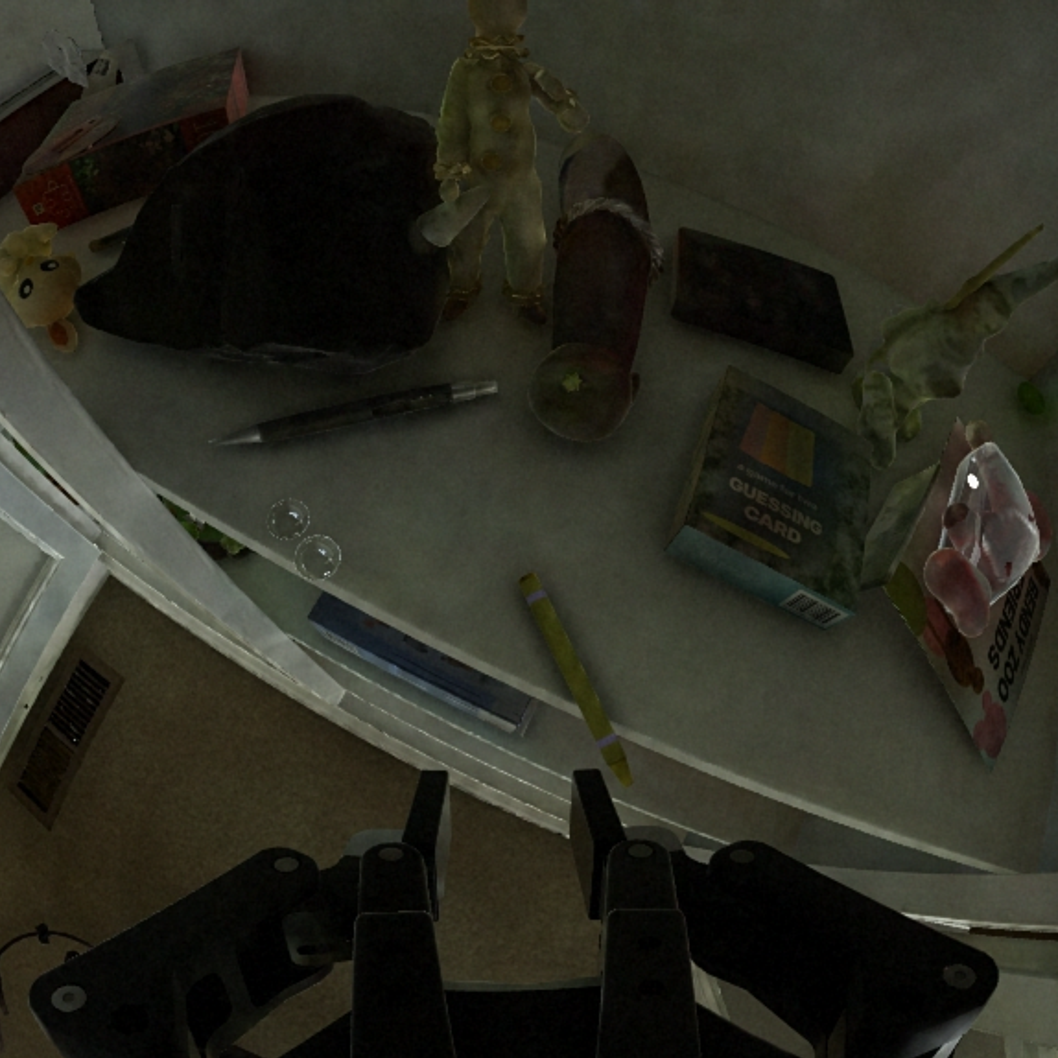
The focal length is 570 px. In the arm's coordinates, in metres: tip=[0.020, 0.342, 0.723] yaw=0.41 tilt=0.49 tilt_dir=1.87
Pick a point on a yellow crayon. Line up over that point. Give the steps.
Yellow crayon: at (566, 657)
Spot straight below the gripper: (468, 792)
Offset right in the picture ≈ 0.026 m
Offset up in the picture ≈ 0.054 m
Picture right, in the arm's axes = (cos(yaw), sin(yaw)) = (cos(0.41), sin(0.41)) = (0.917, 0.399)
Picture up, in the arm's axes = (-sin(yaw), cos(yaw)) = (-0.399, 0.917)
Move = offset right × picture right + offset up × picture up = 0.026 × (0.917, 0.399) + 0.054 × (-0.399, 0.917) = (0.002, 0.060) m
Goal = tip + move = (0.020, 0.342) + (0.002, 0.060) = (0.022, 0.402) m
Length of the move = √(0.002² + 0.060²) = 0.060 m
Lined up already (within 0.02 m)? 0.060 ≥ 0.02, so no
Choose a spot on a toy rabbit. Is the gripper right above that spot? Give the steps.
Toy rabbit: at (35, 282)
Spot straight below the gripper: (468, 792)
Offset right in the picture ≈ -0.289 m
Offset up in the picture ≈ 0.252 m
Picture right, in the arm's axes = (cos(yaw), sin(yaw)) = (cos(0.41), sin(0.41)) = (0.917, 0.399)
Picture up, in the arm's axes = (-sin(yaw), cos(yaw)) = (-0.399, 0.917)
Move = offset right × picture right + offset up × picture up = -0.289 × (0.917, 0.399) + 0.252 × (-0.399, 0.917) = (-0.366, 0.116) m
Goal = tip + move = (0.020, 0.342) + (-0.366, 0.116) = (-0.346, 0.458) m
Length of the move = √((-0.366)² + 0.116²) = 0.384 m
Lined up (within 0.02 m)? 0.384 ≥ 0.02, so no
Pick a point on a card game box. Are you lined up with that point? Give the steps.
Card game box: at (764, 533)
Spot straight below the gripper: (468, 792)
Offset right in the picture ≈ 0.107 m
Offset up in the picture ≈ 0.098 m
Picture right, in the arm's axes = (cos(yaw), sin(yaw)) = (cos(0.41), sin(0.41)) = (0.917, 0.399)
Picture up, in the arm's axes = (-sin(yaw), cos(yaw)) = (-0.399, 0.917)
Move = offset right × picture right + offset up × picture up = 0.107 × (0.917, 0.399) + 0.098 × (-0.399, 0.917) = (0.059, 0.133) m
Goal = tip + move = (0.020, 0.342) + (0.059, 0.133) = (0.079, 0.475) m
Length of the move = √(0.059² + 0.133²) = 0.145 m
Lined up (within 0.02 m)? 0.145 ≥ 0.02, so no
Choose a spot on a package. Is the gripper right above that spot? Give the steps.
Package: at (939, 563)
Spot straight below the gripper: (468, 792)
Offset right in the picture ≈ 0.194 m
Offset up in the picture ≈ 0.080 m
Picture right, in the arm's axes = (cos(yaw), sin(yaw)) = (cos(0.41), sin(0.41)) = (0.917, 0.399)
Picture up, in the arm's axes = (-sin(yaw), cos(yaw)) = (-0.399, 0.917)
Move = offset right × picture right + offset up × picture up = 0.194 × (0.917, 0.399) + 0.080 × (-0.399, 0.917) = (0.146, 0.151) m
Goal = tip + move = (0.020, 0.342) + (0.146, 0.151) = (0.166, 0.493) m
Length of the move = √(0.146² + 0.151²) = 0.210 m
Lined up (within 0.02 m)? 0.210 ≥ 0.02, so no
